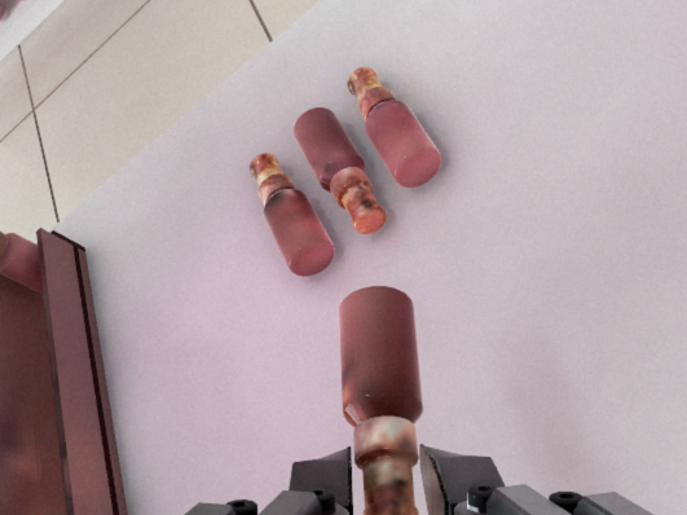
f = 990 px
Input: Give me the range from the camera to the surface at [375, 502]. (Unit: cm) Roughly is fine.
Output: 21 cm
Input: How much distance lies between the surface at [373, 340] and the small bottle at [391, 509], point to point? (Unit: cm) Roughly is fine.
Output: 4 cm
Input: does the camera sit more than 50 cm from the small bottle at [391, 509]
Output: No
